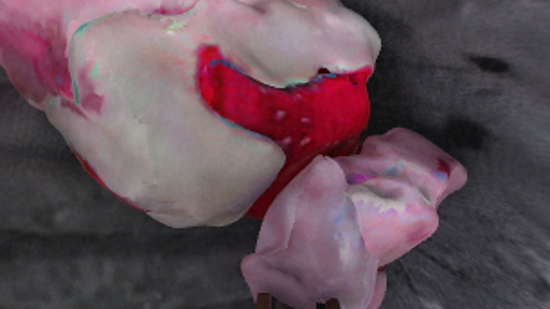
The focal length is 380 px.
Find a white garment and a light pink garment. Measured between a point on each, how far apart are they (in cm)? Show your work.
White garment: at (175, 158), depth ~ 12.1 cm
Light pink garment: at (326, 212), depth ~ 13.4 cm
Gap in the image plane ~ 5.3 cm
Depth gap = 13.4 - 12.1 = 1.3 cm
Distance = sqrt(gap in the image plane**2 + depth gap**2) = sqrt(5.3**2 + 1.3**2) = 5.5 cm
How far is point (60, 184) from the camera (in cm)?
15.1
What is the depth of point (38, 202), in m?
0.145
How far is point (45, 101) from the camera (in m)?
0.151
